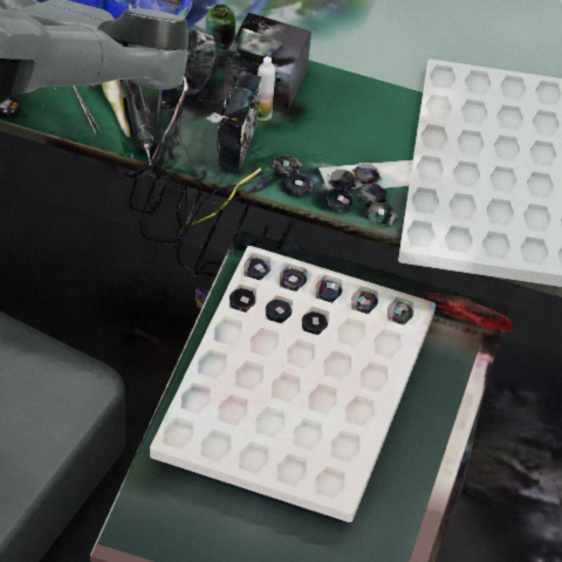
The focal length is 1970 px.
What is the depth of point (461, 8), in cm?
378.0
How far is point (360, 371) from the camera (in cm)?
331.2
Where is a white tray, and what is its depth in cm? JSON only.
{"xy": [303, 423], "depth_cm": 324.8}
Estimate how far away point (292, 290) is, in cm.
341.2
